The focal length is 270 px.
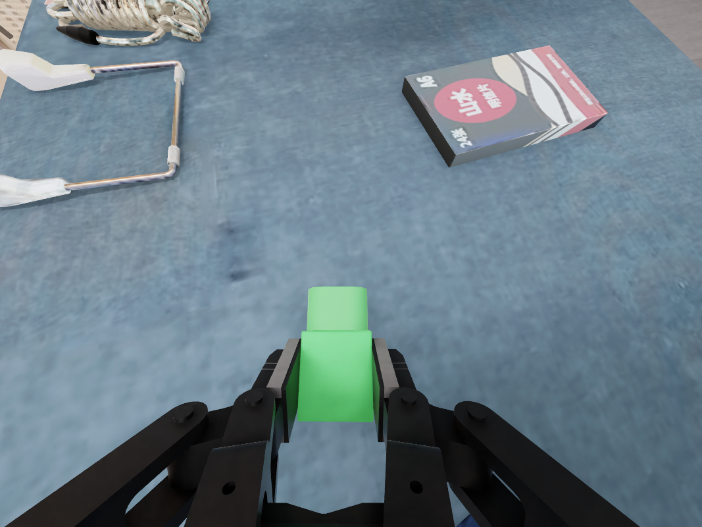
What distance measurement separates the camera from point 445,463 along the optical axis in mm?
75

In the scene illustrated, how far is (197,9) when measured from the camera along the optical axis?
28.1 cm

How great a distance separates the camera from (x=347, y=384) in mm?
111

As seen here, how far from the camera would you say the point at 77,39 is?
0.290 m

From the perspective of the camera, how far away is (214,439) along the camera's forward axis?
73 millimetres

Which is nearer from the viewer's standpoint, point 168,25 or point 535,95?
point 535,95

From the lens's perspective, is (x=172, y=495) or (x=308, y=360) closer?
(x=172, y=495)

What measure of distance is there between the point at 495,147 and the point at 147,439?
279mm

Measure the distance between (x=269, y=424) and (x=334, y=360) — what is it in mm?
44

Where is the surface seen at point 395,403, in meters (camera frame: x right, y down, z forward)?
(0.013, 0.042, 0.080)

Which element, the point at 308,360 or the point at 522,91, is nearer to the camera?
the point at 308,360

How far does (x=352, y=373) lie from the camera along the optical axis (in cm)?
11.2

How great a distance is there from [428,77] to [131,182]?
282mm

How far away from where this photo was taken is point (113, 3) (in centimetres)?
27.2

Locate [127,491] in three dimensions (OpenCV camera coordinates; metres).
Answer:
(-0.048, 0.049, 0.056)

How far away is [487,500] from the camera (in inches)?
2.84

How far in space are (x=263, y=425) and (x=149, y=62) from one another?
0.370 meters
